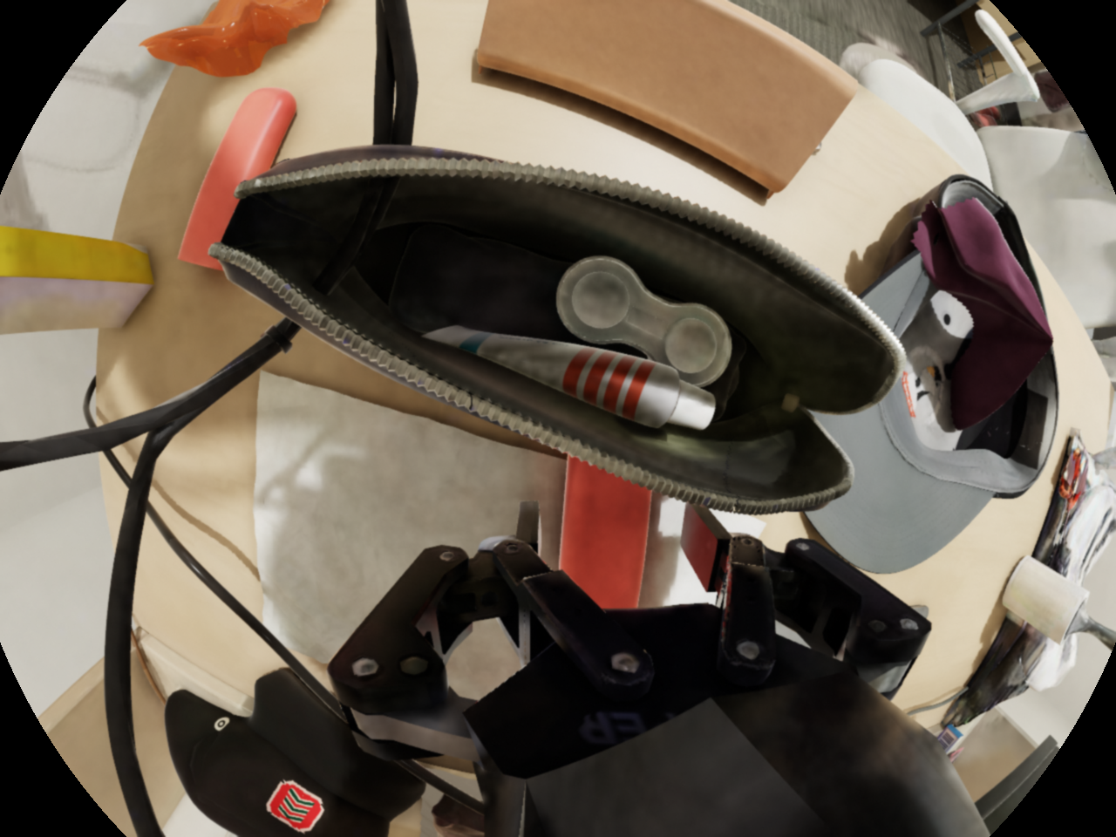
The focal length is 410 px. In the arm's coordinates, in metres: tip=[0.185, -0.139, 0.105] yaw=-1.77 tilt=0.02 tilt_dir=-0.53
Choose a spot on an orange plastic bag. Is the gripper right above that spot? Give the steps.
Orange plastic bag: pixel (253, 62)
Spot straight below the gripper: (608, 513)
Gap right in the picture ~ -0.213 m
Gap up in the picture ~ 0.254 m
Picture right, in the arm's axes = (cos(yaw), sin(yaw)) = (cos(-1.77), sin(-1.77)) = (-0.198, -0.980)
Picture up, in the arm's axes = (-sin(yaw), cos(yaw)) = (0.980, -0.198)
Move = gap right * picture right + gap up * picture up = -0.213 * (-0.198, -0.980) + 0.254 * (0.980, -0.198) = (0.291, 0.158) m
Goal = tip + move = (0.185, -0.139) + (0.291, 0.158) = (0.476, 0.019) m
Distance to move = sqrt(0.291**2 + 0.158**2) = 0.331 m
Lined up (within 0.02 m)? 0.331 >= 0.02, so no
